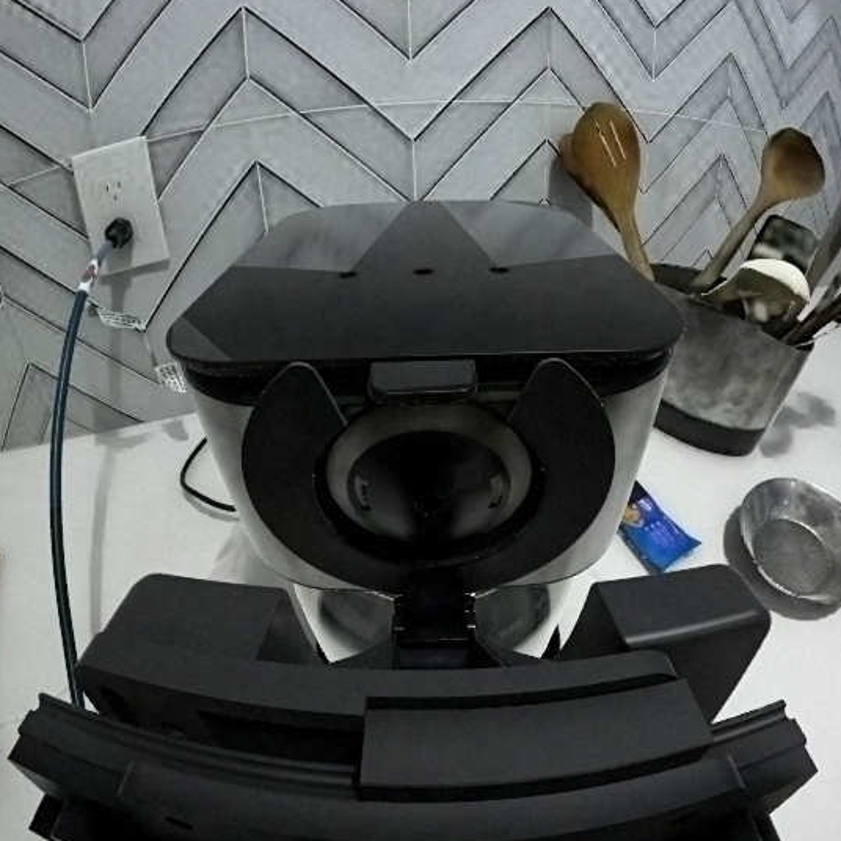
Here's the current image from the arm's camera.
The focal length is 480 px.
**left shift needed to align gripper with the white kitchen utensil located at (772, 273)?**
No.

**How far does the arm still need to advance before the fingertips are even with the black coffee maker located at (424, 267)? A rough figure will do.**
4 cm.

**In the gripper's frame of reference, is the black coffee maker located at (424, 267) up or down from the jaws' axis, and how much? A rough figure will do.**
Up: 12 cm.

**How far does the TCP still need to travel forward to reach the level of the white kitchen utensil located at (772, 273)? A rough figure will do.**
23 cm.

